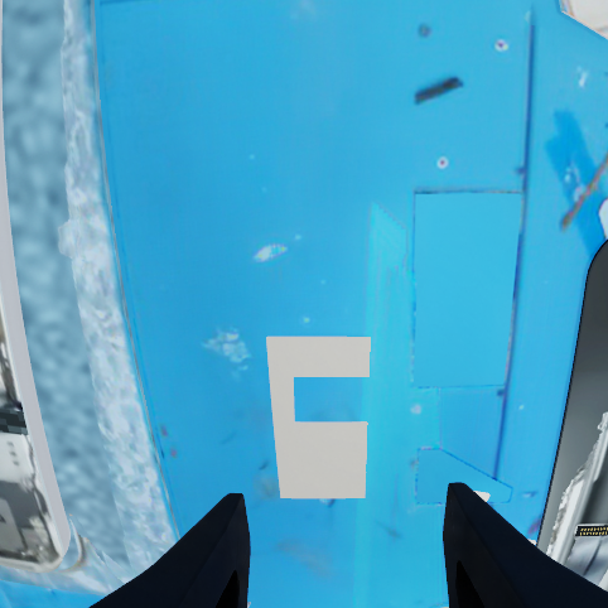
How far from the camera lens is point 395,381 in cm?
11.7

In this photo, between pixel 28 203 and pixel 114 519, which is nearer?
pixel 28 203

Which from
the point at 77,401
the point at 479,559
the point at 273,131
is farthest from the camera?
the point at 77,401

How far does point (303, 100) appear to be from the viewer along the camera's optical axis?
3.82 inches

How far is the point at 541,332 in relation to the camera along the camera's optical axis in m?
0.11

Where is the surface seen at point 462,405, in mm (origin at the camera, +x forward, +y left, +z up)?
(118, -31, -20)

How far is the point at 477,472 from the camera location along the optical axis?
0.12 metres

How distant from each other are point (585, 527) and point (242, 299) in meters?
0.09

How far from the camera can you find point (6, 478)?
0.398 feet

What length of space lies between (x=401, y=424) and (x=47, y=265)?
0.250ft

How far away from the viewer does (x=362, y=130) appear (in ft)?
0.32

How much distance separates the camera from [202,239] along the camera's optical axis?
0.11m

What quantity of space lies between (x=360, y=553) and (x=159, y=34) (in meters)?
0.12

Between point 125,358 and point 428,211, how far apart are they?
0.208 ft

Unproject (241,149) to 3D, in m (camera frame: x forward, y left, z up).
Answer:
(0.101, 0.011, 0.026)

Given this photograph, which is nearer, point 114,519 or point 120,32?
point 120,32

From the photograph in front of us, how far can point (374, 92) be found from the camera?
9.6 centimetres

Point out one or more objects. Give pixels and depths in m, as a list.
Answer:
- light grey angular plate [324,453]: 0.122 m
